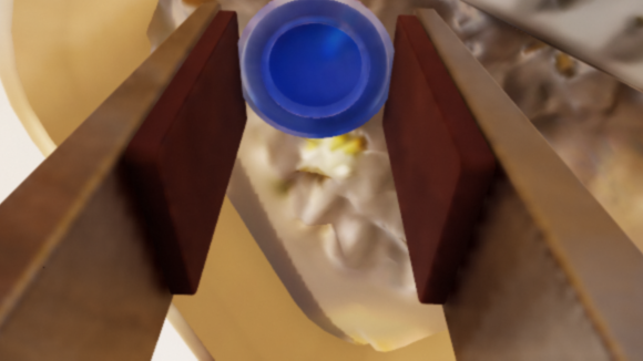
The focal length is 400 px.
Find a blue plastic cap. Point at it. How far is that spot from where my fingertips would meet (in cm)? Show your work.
Where the fingertips would meet: pixel (315, 71), depth: about 7.7 cm
Blue plastic cap: pixel (293, 48), depth: about 7.4 cm
Ahead = object depth - fingertip depth = 7.4 - 7.7 = -0.3 cm
Right of the fingertips: about -0.4 cm
Down from the fingertips: about -0.4 cm
Total distance = sqrt(ahead^2 + right^2 + down^2) = sqrt((-0.3)^2 + (-0.4)^2 + (-0.4)^2) = 0.6 cm
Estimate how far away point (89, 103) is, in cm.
9.7
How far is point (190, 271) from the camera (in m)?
0.05
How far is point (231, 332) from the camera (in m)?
0.11
